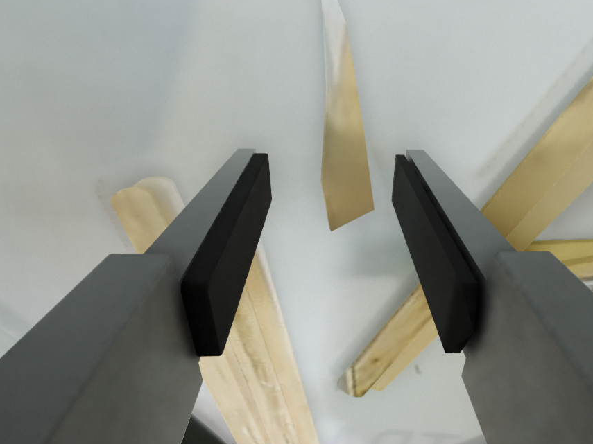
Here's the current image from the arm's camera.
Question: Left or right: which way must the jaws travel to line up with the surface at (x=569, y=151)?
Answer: right

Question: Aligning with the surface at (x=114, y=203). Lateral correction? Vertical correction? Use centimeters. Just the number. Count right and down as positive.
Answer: (-5.8, +1.0)

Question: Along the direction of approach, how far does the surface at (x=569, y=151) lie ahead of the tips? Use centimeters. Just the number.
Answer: 0.8

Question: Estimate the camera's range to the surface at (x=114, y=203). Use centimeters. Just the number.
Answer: 9.2

